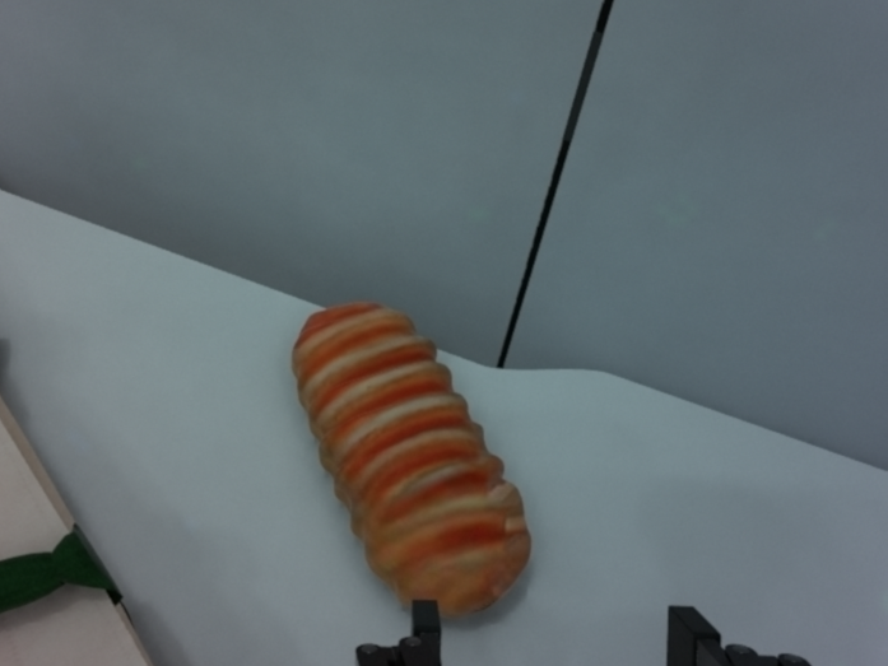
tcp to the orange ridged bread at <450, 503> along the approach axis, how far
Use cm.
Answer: About 7.4 cm
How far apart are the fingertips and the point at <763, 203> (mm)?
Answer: About 193 mm
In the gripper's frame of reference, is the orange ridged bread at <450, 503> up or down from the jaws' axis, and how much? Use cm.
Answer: Up: 1.4 cm
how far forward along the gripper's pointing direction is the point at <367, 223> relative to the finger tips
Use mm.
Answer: About 185 mm
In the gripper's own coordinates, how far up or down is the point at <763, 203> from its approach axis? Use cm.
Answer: Up: 12.7 cm
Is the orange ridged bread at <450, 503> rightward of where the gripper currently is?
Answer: Nope
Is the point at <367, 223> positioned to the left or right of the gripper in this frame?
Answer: Left
